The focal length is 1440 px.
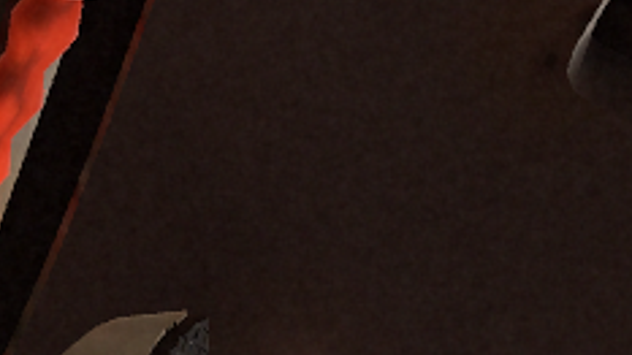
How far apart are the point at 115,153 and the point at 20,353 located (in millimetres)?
44

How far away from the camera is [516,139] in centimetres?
21.6

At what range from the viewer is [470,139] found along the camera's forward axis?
0.217 m

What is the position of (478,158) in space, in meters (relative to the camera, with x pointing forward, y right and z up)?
(0.218, 0.025, 0.003)

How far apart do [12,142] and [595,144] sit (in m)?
0.090

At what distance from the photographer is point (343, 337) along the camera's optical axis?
236mm

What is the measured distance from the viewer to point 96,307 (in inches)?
9.41

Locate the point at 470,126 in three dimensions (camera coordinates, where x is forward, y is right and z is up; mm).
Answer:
(216, 23, 8)

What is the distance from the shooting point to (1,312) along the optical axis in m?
0.253

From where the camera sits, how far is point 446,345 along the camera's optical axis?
0.768ft

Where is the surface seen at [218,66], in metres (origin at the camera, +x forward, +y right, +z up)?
(0.217, -0.015, 0.017)

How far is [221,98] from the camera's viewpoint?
8.62 inches

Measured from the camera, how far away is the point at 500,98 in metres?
0.214

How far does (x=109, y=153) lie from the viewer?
0.226 metres
